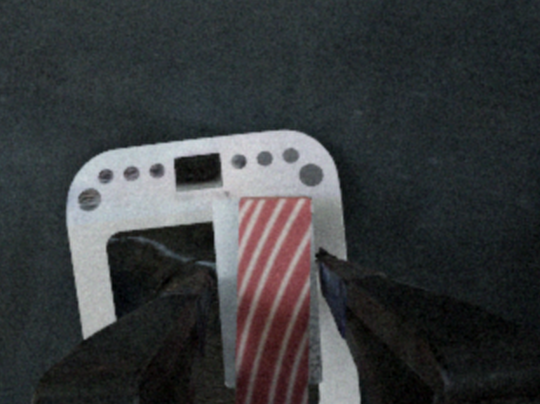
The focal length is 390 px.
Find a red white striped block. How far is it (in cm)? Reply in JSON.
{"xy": [284, 368], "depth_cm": 13.2}
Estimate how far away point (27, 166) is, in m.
0.252
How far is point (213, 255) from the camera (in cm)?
21.9
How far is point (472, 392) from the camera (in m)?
0.071
